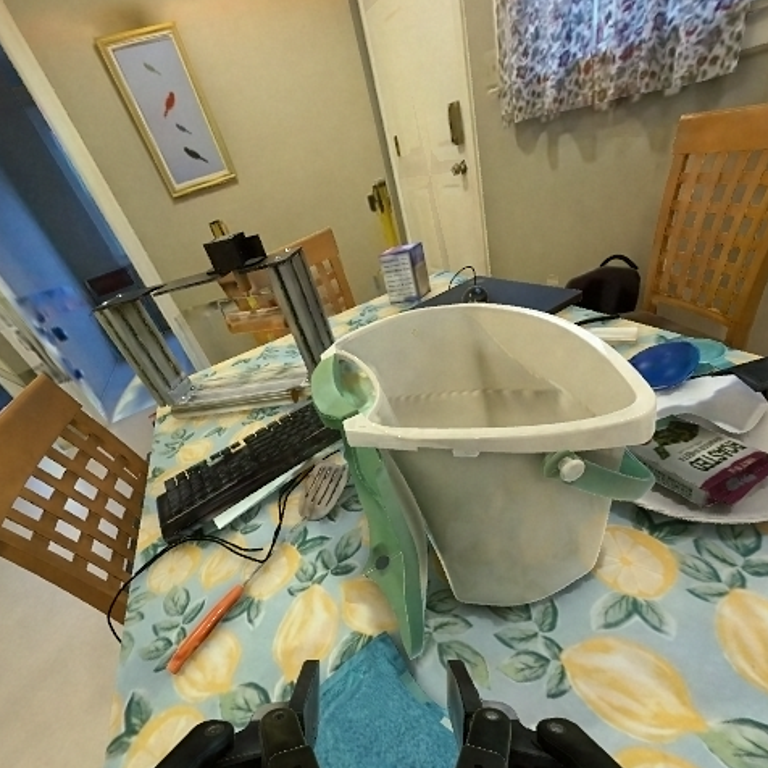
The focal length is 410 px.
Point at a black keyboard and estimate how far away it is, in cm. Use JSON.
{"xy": [244, 465], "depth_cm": 64.2}
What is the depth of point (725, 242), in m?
1.066
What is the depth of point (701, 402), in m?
0.475
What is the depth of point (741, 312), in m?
1.050
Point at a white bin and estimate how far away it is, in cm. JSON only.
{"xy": [421, 434], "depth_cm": 24.1}
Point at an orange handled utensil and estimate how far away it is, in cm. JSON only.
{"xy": [307, 513], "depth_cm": 55.6}
